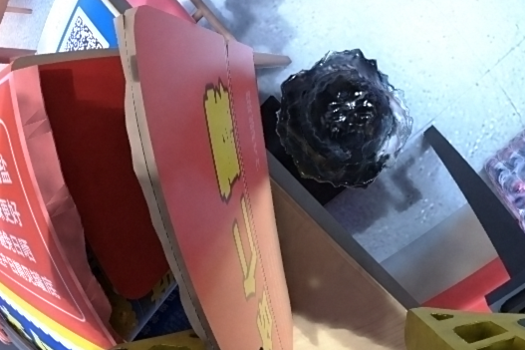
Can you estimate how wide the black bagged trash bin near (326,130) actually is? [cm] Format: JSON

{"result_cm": 28.1}

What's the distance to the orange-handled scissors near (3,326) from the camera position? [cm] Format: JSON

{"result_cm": 11.4}

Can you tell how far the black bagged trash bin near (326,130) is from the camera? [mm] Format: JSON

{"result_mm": 874}

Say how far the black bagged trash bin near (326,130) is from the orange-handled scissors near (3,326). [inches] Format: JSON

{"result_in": 33.1}

